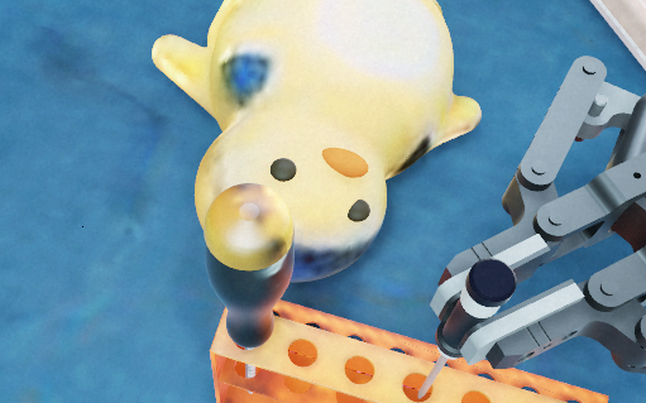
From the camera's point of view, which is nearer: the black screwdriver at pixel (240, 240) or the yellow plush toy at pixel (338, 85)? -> black screwdriver
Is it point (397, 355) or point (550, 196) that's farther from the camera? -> point (397, 355)
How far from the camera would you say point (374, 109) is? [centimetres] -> 43.1
